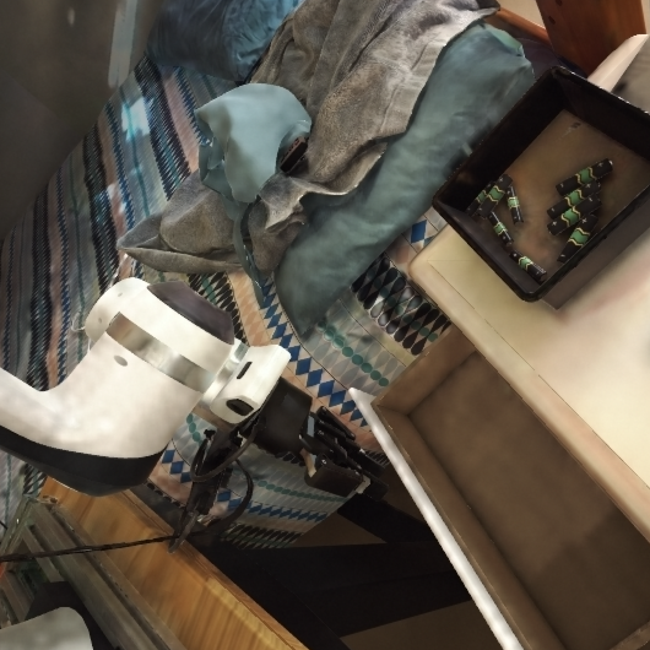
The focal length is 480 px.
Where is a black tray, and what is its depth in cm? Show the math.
Pixel: (570, 106)
Endpoints: (505, 116), (631, 242)
Span in the image = sqrt((631 - 505)^2 + (242 - 116)^2) = 178 px
Real span: about 17.1 cm
Distance = focal length * real span / span in the image = 480 * 17.1 / 178 = 46.1 cm
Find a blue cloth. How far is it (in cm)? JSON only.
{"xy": [260, 128], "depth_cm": 61.6}
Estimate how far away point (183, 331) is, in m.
0.375
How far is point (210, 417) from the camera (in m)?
0.480
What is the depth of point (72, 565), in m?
0.484
